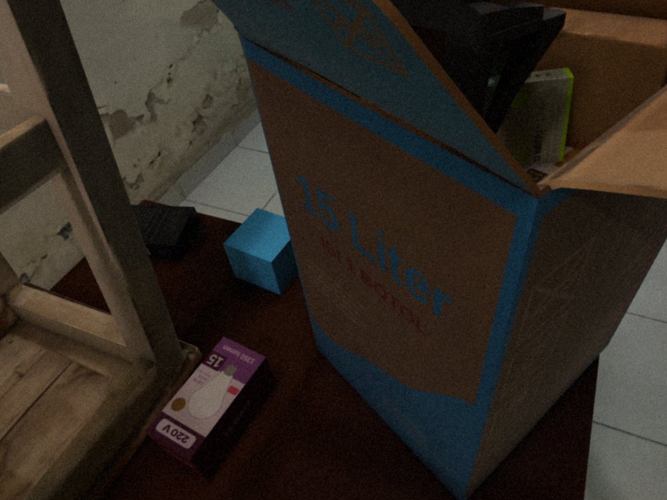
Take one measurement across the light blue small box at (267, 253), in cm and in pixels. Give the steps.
Physical size ≈ 11.2 cm
Endpoints: (238, 227), (293, 278)
Apparent size = √((293 − 238)² + (278 − 227)²) = 75 px
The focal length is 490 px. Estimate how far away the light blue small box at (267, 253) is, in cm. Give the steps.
Depth = focal length × physical size ÷ apparent size = 490 × 11.2 ÷ 75 = 73.2 cm
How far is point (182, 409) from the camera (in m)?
0.538
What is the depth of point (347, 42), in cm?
19.0
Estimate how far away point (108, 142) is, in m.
0.417
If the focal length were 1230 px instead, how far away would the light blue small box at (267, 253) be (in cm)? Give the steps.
Depth = focal length × physical size ÷ apparent size = 1230 × 11.2 ÷ 75 = 183.7 cm
